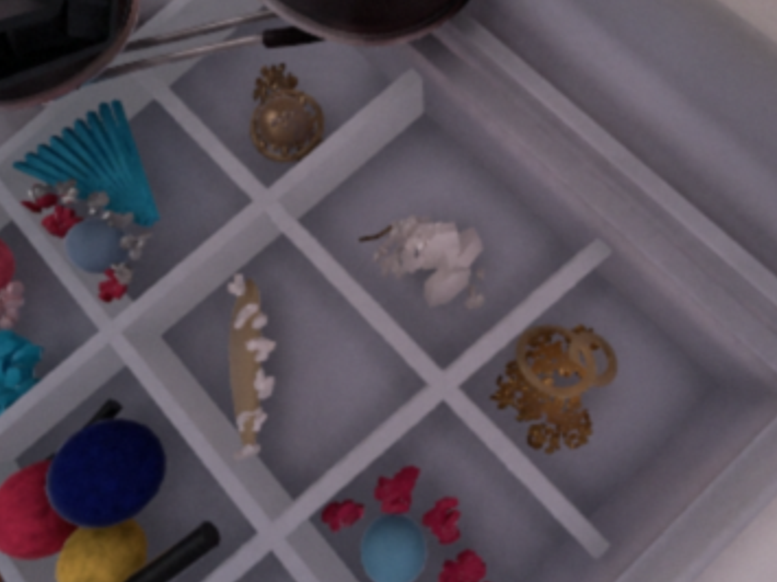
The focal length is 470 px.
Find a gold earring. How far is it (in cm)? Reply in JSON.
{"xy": [285, 134], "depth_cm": 11.4}
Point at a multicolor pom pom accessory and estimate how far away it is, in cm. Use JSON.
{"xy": [20, 517], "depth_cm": 9.5}
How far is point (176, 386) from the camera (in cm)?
10.5
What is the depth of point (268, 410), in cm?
11.2
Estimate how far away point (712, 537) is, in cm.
7.9
